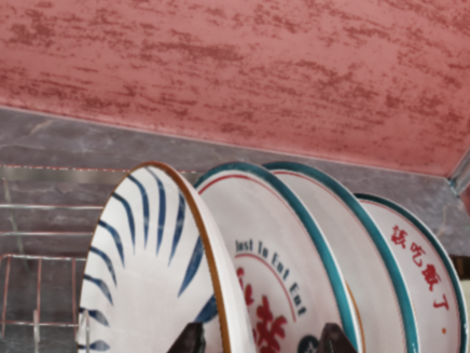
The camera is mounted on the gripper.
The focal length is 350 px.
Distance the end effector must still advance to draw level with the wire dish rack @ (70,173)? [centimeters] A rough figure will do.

14 centimeters

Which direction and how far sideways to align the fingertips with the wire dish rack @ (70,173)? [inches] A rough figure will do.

left: 5 inches

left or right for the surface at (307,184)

right

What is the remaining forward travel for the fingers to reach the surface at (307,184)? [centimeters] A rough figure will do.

9 centimeters

